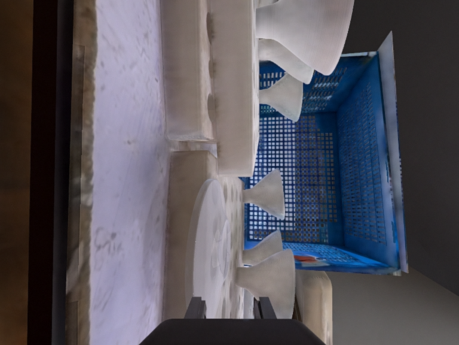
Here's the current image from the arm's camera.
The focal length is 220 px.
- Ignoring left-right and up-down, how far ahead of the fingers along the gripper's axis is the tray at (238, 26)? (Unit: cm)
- Along the tool axis, the tray at (238, 26) sits beyond the tool tip by 9.7 centimetres.
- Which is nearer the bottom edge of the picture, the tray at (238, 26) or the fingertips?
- The fingertips are closer to the bottom edge than the tray at (238, 26).
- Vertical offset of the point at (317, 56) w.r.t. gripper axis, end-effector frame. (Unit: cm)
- The gripper-frame vertical offset from the gripper line to the point at (317, 56) comes out to 18.4 centimetres up.
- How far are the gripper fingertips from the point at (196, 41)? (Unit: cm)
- The point at (196, 41) is located 18.4 centimetres from the end effector's fingertips.
